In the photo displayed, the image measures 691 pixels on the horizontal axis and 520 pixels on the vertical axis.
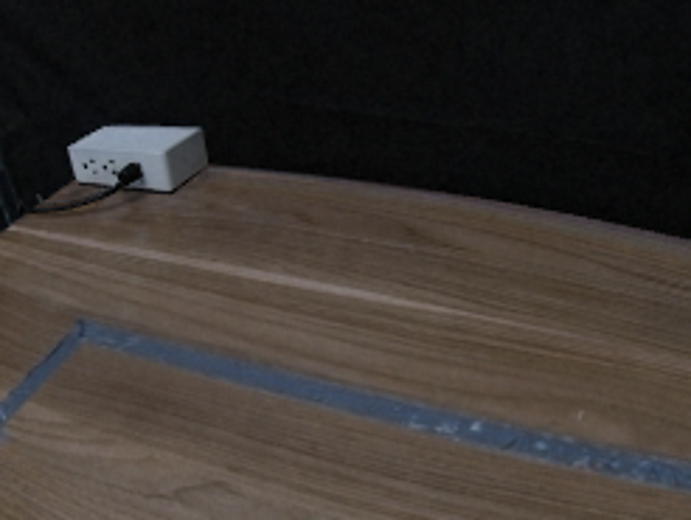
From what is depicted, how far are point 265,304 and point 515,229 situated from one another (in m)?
0.220

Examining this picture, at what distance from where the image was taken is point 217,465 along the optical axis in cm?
28.8

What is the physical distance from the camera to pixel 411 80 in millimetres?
478

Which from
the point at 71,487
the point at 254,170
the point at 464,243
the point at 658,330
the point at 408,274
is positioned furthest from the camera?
the point at 254,170

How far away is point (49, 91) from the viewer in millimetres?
606

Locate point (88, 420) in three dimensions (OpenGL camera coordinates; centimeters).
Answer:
(-15.4, -9.4, -31.6)

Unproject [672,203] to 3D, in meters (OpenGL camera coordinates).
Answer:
(0.280, 0.054, -0.445)

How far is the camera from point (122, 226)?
0.514 metres

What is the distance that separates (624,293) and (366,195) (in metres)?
0.246

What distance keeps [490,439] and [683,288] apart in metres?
0.228

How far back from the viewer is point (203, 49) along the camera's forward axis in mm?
529

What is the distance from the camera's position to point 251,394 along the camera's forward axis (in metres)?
0.331

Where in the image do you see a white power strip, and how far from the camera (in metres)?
(116, 158), 0.560 metres

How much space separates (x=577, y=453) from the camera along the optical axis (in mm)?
282

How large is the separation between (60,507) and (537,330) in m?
0.310

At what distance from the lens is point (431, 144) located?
0.510 metres

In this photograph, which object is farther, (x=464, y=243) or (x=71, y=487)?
(x=464, y=243)

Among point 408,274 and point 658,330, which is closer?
point 658,330
